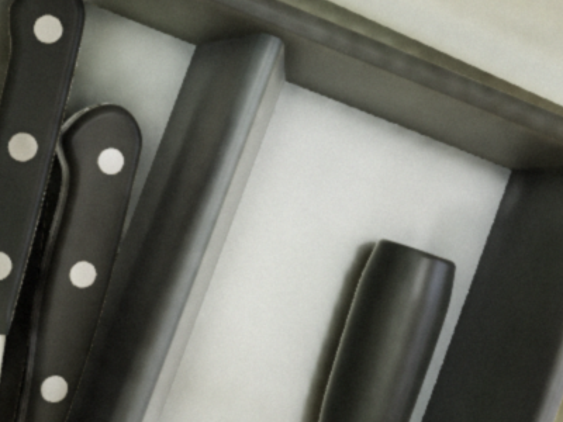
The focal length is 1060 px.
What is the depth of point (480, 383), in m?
0.33
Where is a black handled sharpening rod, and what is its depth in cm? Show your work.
Position in the image: (380, 339)
Edge pixels: (344, 328), (431, 357)
Size in pixels = √((431 - 344)² + (357 - 328)²) = 92 px
Real size ≈ 2.7 cm
Distance from the camera = focal length × real size / size in pixels = 1060 × 2.7 / 92 = 31.1 cm
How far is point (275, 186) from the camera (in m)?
0.33
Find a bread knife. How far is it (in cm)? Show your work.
Position in the image: (95, 162)
Edge pixels: (42, 259), (112, 270)
Size in pixels = √((112 - 42)² + (270 - 259)²) = 71 px
Real size ≈ 2.1 cm
Distance from the camera = focal length × real size / size in pixels = 1060 × 2.1 / 71 = 31.4 cm
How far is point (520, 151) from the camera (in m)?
0.32
